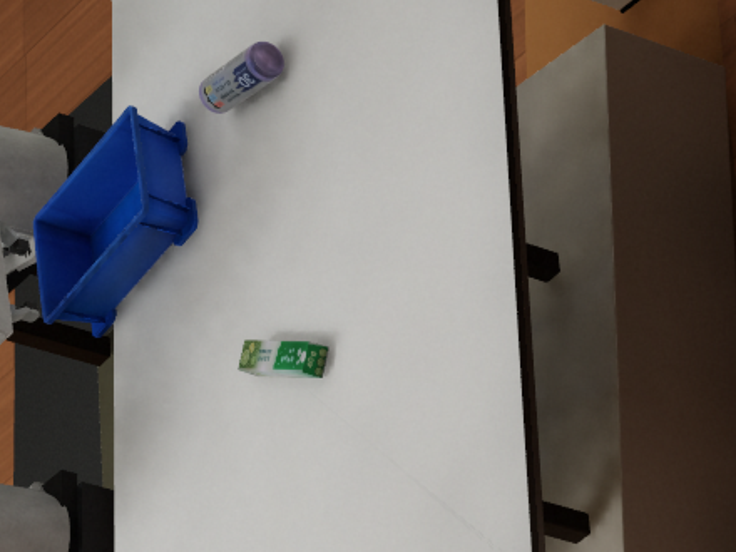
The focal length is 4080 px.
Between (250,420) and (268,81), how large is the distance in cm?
40.3

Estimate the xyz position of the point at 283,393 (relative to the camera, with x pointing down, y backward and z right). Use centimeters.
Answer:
(12.8, -444.2, -9.2)

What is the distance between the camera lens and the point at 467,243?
4201 millimetres

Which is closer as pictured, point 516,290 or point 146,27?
point 516,290

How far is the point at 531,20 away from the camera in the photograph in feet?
18.693

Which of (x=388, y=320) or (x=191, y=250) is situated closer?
(x=388, y=320)

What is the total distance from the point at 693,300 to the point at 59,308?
0.814 m

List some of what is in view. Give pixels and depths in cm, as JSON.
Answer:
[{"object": "blue container", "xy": [139, 221], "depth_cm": 468.3}, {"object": "purple cylinder", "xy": [260, 56], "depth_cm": 462.0}, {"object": "long box", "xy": [273, 358], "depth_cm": 442.5}]

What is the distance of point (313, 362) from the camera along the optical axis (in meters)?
4.373

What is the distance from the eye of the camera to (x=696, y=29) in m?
5.343

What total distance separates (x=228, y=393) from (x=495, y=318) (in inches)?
20.56

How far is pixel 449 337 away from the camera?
418.4 cm

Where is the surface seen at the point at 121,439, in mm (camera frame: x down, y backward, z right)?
(189, -4734, -286)

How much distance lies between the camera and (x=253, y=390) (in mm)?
4500

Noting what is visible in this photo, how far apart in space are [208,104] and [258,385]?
1.227 ft

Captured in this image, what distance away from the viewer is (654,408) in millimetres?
4953

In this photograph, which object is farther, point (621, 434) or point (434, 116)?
point (621, 434)

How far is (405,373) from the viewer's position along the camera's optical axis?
13.903 feet
